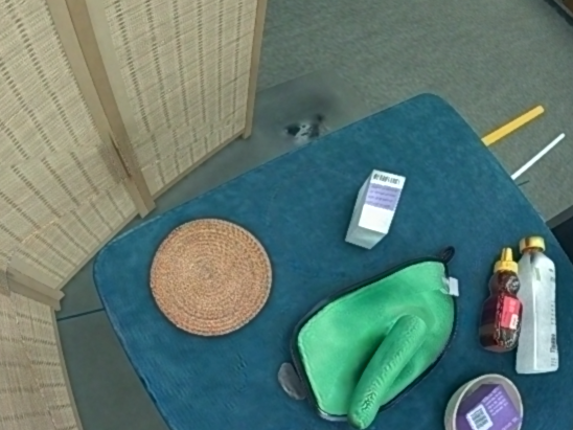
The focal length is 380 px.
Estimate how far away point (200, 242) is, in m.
0.490
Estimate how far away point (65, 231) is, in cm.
90.7
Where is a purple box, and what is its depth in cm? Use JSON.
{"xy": [483, 423], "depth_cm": 38.4}
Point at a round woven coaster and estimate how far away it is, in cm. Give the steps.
Pixel: (192, 259)
Edge pixels: (168, 318), (251, 234)
Size in the image = √((251 − 168)² + (318 − 234)²) = 118 px
Real size ≈ 15.6 cm
Distance = focal length × real size / size in the image = 380 × 15.6 / 118 = 50.2 cm
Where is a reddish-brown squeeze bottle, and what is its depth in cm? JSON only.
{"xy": [497, 330], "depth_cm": 46.8}
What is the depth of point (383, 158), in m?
0.609
